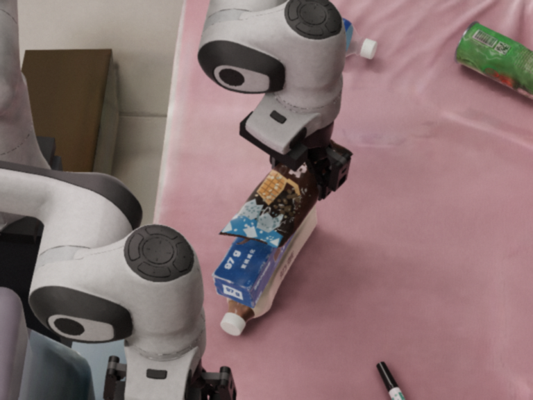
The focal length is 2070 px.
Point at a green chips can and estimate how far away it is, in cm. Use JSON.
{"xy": [488, 51], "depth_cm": 299.9}
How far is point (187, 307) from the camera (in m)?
2.12
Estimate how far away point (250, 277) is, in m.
2.72
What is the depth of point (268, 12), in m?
2.49
